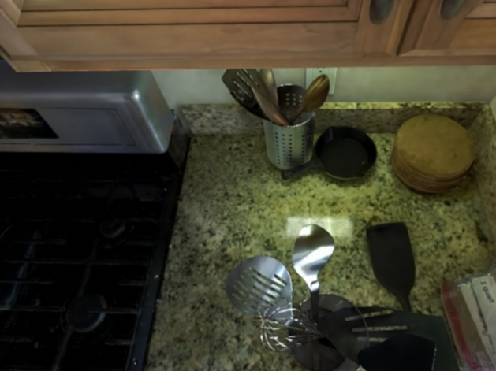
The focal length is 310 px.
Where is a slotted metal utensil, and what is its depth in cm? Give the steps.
Pixel: (260, 265)
Opposite edges: (225, 286), (291, 286)
Apparent size = 291 - 225 = 66 px
True size ≈ 10.1 cm
Distance from the camera = focal length * true size / apparent size = 310 * 10.1 / 66 = 47.4 cm
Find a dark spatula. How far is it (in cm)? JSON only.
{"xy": [405, 367], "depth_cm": 39.5}
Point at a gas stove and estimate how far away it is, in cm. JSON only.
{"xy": [86, 276], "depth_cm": 68.4}
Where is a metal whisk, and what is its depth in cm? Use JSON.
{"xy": [264, 318], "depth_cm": 41.2}
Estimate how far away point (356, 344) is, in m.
0.47
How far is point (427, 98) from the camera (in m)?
0.76
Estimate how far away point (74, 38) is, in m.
0.26
